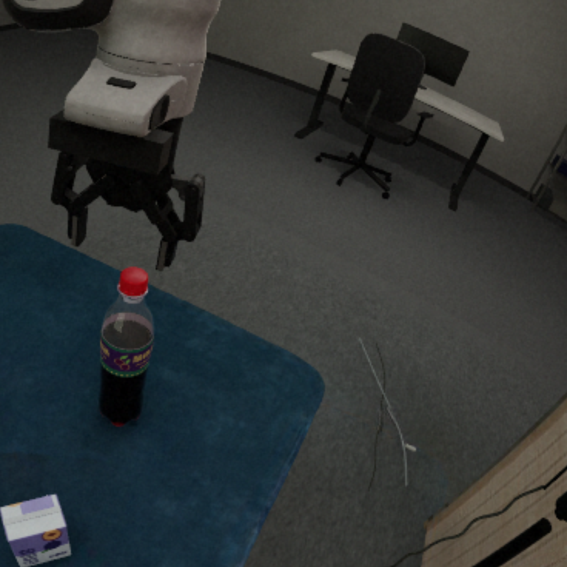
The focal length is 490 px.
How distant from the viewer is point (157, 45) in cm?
32.3

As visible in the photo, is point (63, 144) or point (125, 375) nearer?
point (63, 144)

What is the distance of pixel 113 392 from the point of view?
22.15 inches

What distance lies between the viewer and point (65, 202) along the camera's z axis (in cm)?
44.1

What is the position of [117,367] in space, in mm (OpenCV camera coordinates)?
(-189, 94, 534)

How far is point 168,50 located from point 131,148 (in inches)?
3.12

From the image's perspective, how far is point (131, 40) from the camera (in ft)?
1.047

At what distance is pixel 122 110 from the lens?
0.307 metres

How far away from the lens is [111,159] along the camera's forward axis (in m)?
0.337

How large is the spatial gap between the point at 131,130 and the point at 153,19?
0.086 meters

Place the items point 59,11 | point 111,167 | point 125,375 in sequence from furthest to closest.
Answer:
1. point 125,375
2. point 111,167
3. point 59,11

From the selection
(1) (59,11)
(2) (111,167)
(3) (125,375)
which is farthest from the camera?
(3) (125,375)

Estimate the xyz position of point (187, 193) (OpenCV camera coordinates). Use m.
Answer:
(-0.083, -0.080, 0.421)

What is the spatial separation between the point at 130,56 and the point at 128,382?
1.228ft

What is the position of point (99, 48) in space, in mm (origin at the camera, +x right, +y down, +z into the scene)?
(-139, -186, 335)

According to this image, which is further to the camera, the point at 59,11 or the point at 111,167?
the point at 111,167

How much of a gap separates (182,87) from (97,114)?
0.242 ft

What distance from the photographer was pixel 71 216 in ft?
1.475

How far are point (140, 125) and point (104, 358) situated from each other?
0.316m

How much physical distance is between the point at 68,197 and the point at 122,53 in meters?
0.169

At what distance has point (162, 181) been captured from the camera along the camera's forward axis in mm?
417

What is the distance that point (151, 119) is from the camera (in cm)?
32.2

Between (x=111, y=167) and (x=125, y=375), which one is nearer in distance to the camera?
(x=111, y=167)
